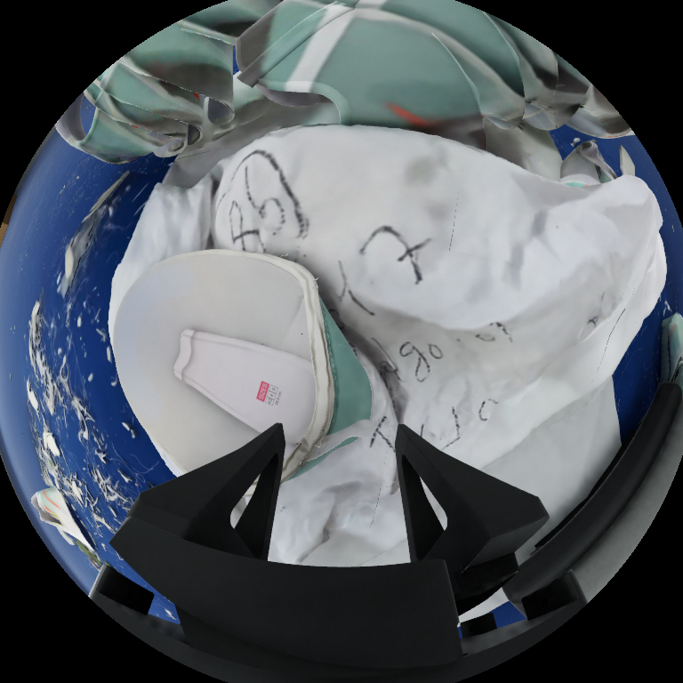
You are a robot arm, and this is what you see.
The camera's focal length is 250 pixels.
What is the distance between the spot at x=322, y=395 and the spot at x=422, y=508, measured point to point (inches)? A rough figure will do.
I get 3 inches.
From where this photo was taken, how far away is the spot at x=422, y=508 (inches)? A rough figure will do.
Maybe 3 inches.
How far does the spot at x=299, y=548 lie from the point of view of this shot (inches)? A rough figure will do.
The depth is 7 inches.
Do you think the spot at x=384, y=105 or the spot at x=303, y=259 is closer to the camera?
The spot at x=384, y=105.
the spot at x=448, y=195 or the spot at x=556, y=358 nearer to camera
The spot at x=448, y=195 is nearer.
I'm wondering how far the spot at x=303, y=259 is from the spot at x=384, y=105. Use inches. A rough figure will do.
Straight line: 5 inches.
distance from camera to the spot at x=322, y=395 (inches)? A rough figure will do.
The spot at x=322, y=395 sits about 5 inches away.
